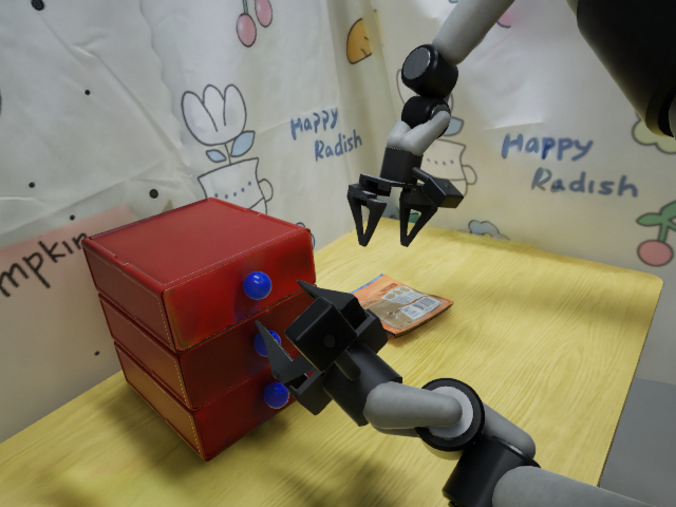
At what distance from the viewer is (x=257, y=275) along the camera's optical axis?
52.6 cm

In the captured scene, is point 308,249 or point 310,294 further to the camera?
point 308,249

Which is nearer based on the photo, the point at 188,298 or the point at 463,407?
the point at 463,407

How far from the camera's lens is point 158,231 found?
62.5cm

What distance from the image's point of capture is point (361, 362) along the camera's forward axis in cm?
43.9

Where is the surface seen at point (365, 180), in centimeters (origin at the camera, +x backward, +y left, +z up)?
(-73.1, -4.0, 10.6)

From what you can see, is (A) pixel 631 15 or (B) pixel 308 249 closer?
(A) pixel 631 15

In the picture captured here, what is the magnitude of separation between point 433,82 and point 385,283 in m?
0.345

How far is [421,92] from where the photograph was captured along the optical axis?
2.354 ft

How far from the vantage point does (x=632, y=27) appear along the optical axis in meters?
0.184

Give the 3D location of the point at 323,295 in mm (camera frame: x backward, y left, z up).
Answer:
(-483, 14, -40)

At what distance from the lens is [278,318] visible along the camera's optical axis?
1.935 feet

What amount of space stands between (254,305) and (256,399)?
12.1cm

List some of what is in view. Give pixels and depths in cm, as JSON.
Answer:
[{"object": "orange food package", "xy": [400, 301], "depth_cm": 79.7}]

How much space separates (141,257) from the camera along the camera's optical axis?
21.99 inches

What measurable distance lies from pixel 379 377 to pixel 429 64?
45.5 centimetres

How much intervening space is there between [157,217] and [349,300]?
341 millimetres

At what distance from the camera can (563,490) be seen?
0.306m
